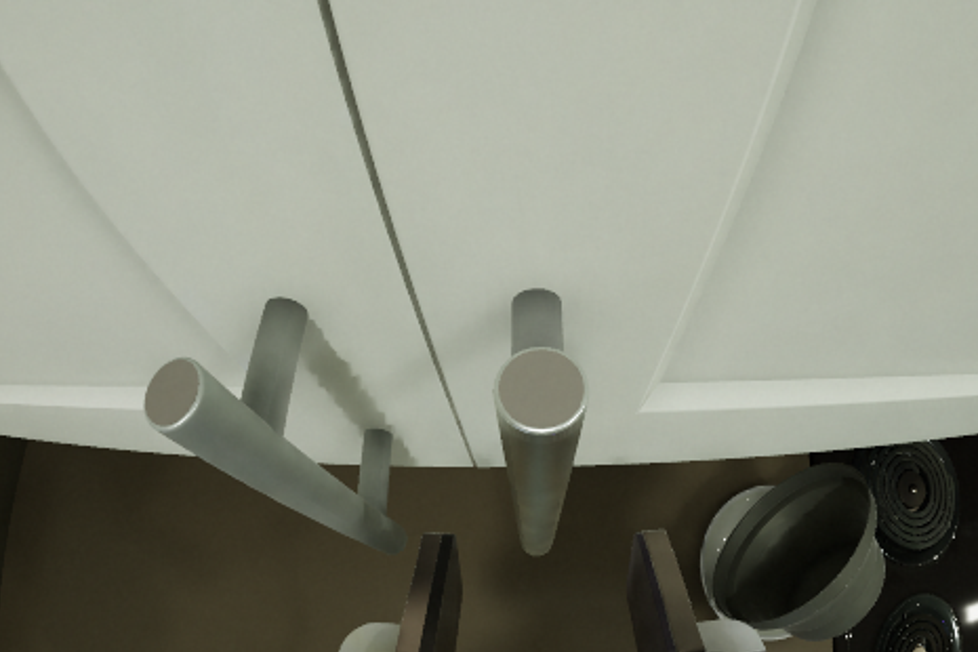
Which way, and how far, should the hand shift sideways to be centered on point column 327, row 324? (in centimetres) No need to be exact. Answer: 5 centimetres left
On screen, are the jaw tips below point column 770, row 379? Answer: yes
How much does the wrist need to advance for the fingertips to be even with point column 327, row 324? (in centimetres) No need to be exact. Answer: 1 centimetre
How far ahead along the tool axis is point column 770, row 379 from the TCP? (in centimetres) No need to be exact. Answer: 5 centimetres
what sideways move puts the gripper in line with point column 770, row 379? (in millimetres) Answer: 72 millimetres right
